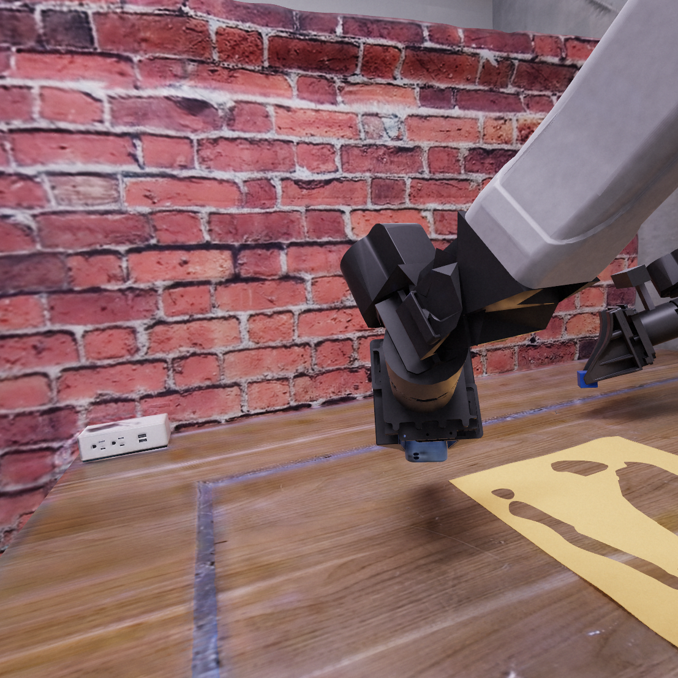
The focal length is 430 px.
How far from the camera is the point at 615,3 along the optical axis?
50.08 inches

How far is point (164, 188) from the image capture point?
2.715 ft

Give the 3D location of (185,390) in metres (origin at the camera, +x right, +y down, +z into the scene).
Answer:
(-0.308, 0.104, 0.869)

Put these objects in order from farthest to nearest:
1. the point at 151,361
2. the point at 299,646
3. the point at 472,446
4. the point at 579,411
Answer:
the point at 151,361
the point at 579,411
the point at 472,446
the point at 299,646

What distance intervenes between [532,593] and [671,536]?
0.171 meters

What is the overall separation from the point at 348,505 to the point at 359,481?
62mm

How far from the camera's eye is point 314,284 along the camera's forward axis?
3.034 ft

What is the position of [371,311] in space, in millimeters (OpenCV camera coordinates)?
(24, -20, 316)

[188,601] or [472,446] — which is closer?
[188,601]

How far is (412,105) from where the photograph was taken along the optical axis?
0.997 m

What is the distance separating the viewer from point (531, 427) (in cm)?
71.8

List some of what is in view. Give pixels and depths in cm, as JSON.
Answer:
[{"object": "white box", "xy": [92, 450], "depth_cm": 74.2}, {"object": "pale yellow sheet", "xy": [593, 510], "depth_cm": 46.3}]

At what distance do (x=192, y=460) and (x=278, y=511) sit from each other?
0.250 m

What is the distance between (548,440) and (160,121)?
89.6 centimetres

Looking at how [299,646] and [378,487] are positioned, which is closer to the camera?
[299,646]

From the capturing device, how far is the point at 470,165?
1021mm

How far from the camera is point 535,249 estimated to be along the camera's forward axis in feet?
0.623

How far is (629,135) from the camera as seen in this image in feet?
0.526
